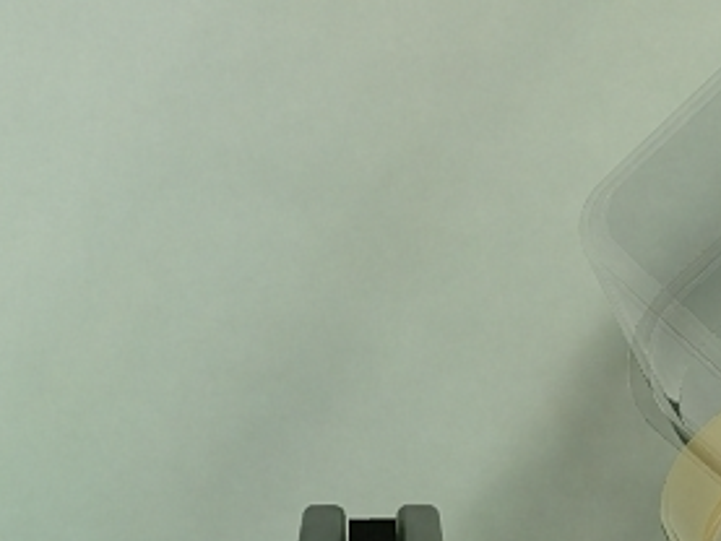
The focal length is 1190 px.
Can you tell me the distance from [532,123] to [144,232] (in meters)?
0.087

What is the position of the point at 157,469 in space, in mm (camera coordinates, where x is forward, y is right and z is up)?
(285, -48, -47)

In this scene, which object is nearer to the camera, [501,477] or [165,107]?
[165,107]

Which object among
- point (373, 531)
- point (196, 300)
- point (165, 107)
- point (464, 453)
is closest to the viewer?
point (373, 531)

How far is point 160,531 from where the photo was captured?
0.293 m

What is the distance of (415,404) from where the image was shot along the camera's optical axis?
0.286 m

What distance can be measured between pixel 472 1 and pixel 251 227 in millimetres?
68

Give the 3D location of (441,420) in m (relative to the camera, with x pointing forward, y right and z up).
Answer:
(0.290, 0.019, -0.036)

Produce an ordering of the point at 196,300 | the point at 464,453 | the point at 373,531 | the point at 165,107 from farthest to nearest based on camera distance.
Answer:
1. the point at 464,453
2. the point at 196,300
3. the point at 165,107
4. the point at 373,531

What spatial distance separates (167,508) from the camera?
11.44 inches

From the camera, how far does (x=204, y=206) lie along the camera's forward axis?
255mm

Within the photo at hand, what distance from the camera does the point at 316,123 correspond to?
25.0cm

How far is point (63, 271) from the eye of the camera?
258mm

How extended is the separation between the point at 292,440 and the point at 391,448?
24 mm

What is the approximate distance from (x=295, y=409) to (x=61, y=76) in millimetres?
95

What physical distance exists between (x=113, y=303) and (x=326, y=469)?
0.068m

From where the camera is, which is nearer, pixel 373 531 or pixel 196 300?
pixel 373 531

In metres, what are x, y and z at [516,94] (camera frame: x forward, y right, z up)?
(0.253, 0.033, 0.038)

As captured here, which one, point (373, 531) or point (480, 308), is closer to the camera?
point (373, 531)

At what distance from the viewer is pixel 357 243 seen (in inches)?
10.40

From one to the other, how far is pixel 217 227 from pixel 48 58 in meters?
0.050

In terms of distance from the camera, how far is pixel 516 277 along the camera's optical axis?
0.898ft

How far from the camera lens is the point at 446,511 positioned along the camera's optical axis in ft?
0.993
